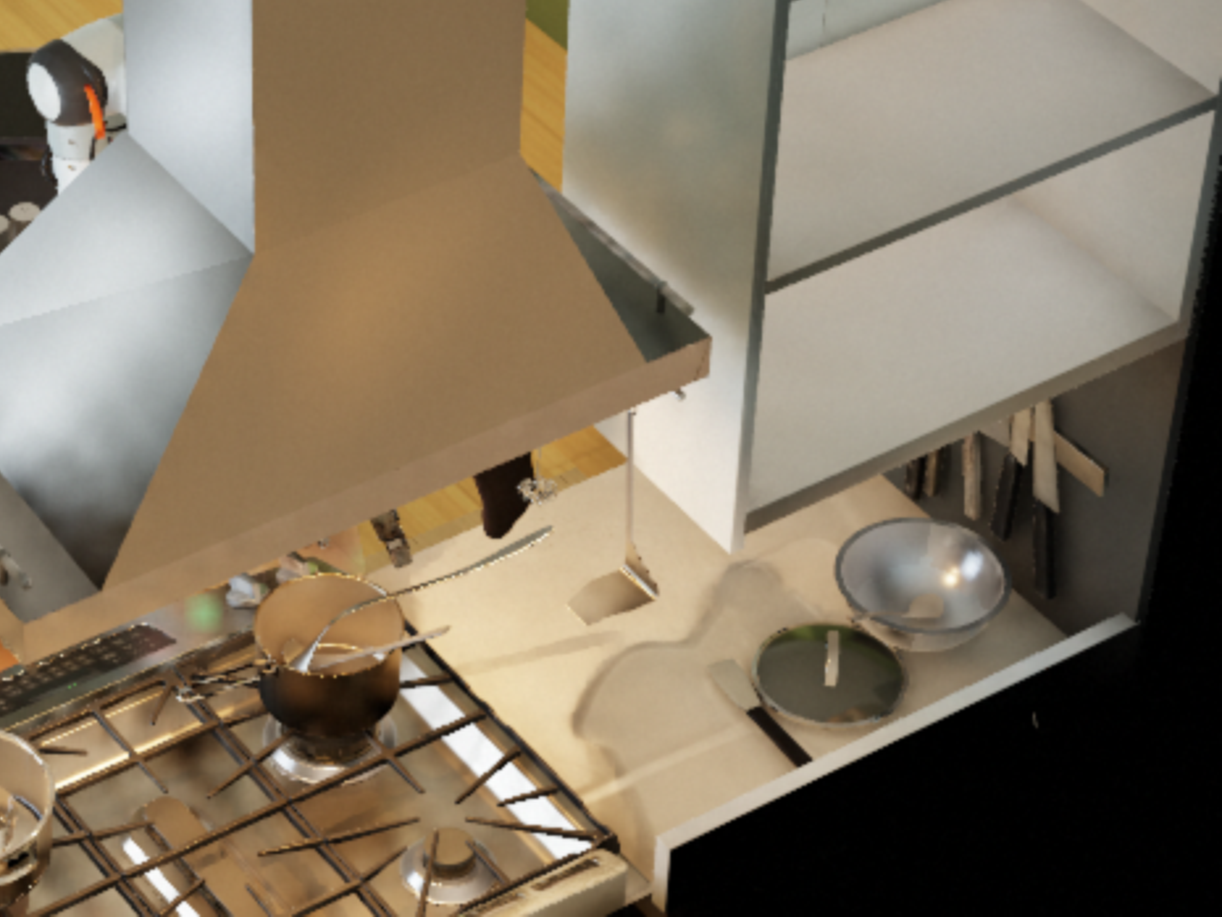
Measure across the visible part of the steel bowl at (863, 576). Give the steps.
True span ≈ 20.7 cm
Edge pixels: (836, 584), (1011, 584)
Span in pixels = 1011 - 836 = 175 px
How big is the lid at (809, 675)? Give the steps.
True span ≈ 18.5 cm
Edge pixels: (752, 675), (909, 675)
Span in pixels = 909 - 752 = 157 px
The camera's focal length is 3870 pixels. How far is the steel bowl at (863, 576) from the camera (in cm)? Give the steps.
Depth = focal length * true span / span in pixels = 3870 * 20.7 / 175 = 457.8 cm
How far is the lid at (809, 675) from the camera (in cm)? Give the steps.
Depth = focal length * true span / span in pixels = 3870 * 18.5 / 157 = 456.0 cm
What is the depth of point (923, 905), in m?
4.576
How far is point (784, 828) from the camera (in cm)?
430.8
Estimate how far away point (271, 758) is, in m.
4.492
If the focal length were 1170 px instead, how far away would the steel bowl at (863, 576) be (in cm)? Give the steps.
Depth = focal length * true span / span in pixels = 1170 * 20.7 / 175 = 138.4 cm
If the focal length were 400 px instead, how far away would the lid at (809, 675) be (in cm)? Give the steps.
Depth = focal length * true span / span in pixels = 400 * 18.5 / 157 = 47.1 cm
